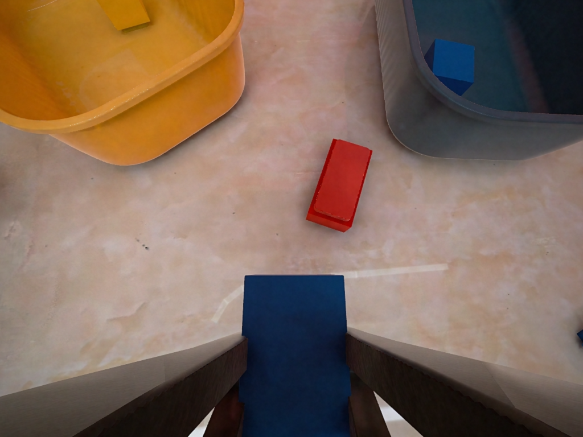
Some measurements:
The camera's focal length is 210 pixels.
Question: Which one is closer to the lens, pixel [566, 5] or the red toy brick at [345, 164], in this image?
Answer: the red toy brick at [345, 164]

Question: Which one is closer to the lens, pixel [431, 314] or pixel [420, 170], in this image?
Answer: pixel [431, 314]

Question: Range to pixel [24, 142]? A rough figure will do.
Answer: 18 cm

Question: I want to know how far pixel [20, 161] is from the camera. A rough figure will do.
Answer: 18 cm

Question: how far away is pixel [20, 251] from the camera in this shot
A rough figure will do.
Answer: 16 cm

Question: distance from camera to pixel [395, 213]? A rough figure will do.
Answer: 17 cm

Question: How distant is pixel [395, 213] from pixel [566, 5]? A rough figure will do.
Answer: 23 cm

